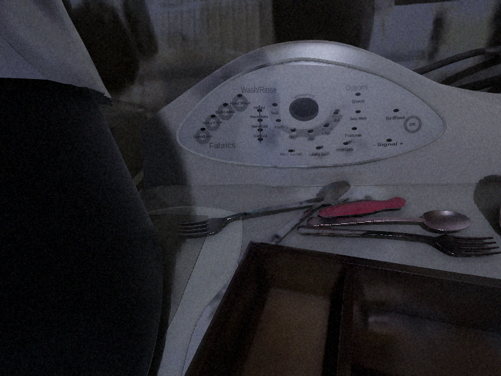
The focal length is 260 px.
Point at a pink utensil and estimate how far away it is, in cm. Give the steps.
Position in the image: (367, 208)
Endpoints: (317, 213), (405, 200)
Apparent span = sqrt((405 - 317)^2 + (213 - 200)^2) = 89 px
Real span: about 10.4 cm
Distance = focal length * real span / apparent span = 260 * 10.4 / 89 = 30.4 cm
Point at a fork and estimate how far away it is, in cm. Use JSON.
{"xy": [218, 224], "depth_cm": 28.2}
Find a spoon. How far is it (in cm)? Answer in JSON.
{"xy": [343, 190], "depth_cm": 32.9}
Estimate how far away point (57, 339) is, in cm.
10.2
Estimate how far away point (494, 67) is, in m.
0.63
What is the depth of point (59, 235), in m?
0.11
